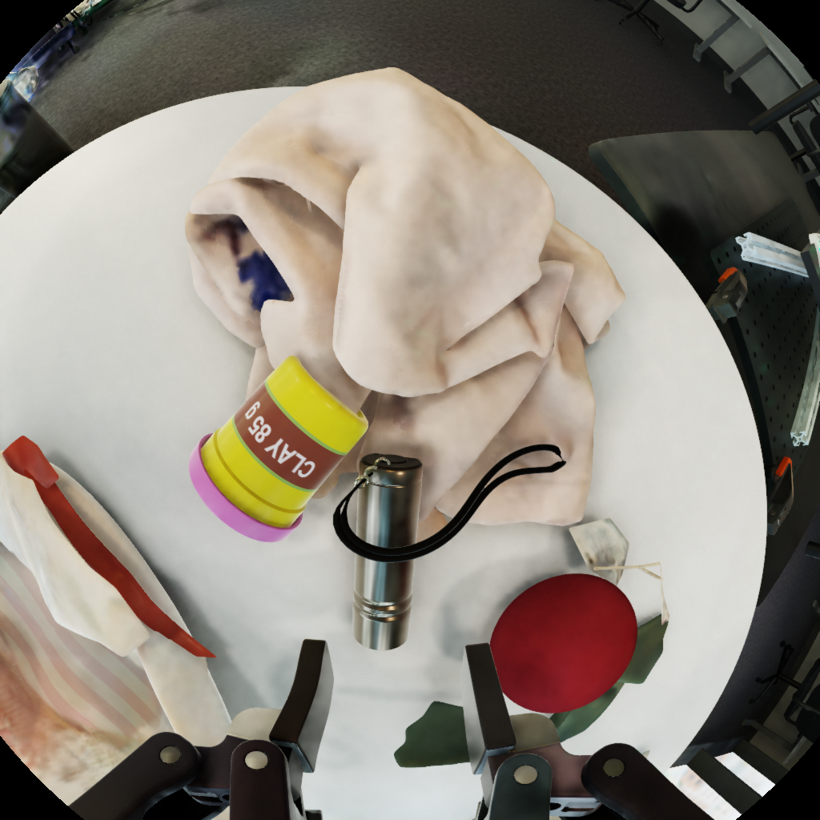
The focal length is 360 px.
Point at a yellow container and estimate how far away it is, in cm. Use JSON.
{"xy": [295, 428], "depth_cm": 10.7}
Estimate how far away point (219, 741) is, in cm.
9.7
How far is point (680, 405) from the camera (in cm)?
19.2
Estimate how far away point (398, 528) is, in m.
0.131
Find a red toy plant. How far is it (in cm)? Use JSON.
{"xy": [540, 660], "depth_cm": 11.3}
